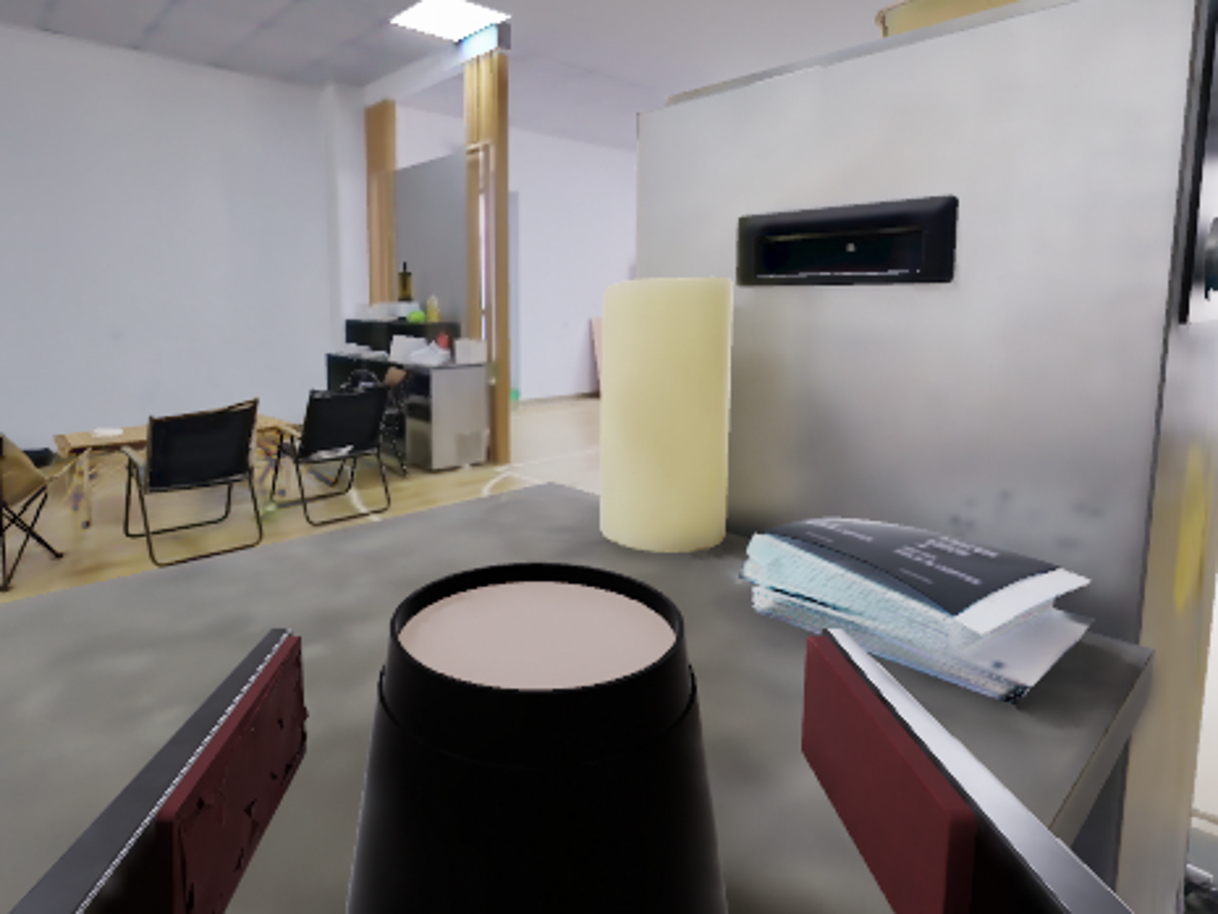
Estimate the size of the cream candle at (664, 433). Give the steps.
Real size ≈ 14.6 cm
Edge pixels: (661, 552), (668, 277)
Size in the image = √((668 − 661)² + (552 − 277)²) = 275 px
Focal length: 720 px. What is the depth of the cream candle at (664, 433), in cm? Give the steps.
Distance = focal length × real size ÷ size in the image = 720 × 14.6 ÷ 275 = 38.2 cm
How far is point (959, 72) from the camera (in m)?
0.332
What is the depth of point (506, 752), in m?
0.112
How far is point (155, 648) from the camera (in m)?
0.280
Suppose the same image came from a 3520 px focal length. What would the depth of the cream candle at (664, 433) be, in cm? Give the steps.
Distance = focal length × real size ÷ size in the image = 3520 × 14.6 ÷ 275 = 186.9 cm
